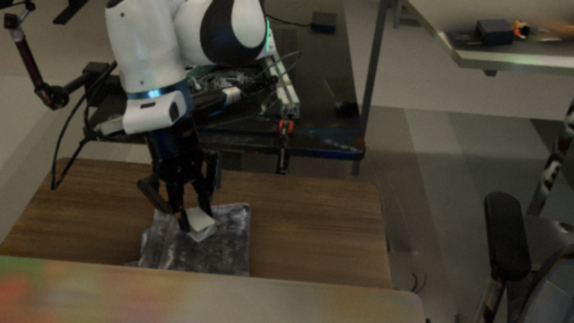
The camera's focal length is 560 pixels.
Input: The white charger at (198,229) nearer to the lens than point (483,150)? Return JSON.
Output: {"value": true}
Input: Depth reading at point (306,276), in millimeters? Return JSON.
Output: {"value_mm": 887}
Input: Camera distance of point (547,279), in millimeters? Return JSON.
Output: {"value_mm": 972}
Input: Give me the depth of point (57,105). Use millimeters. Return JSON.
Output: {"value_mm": 1174}
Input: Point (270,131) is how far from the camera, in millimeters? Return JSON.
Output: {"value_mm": 1198}
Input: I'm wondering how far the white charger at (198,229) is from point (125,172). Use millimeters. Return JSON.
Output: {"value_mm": 298}
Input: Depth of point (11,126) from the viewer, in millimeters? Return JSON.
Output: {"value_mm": 2454}
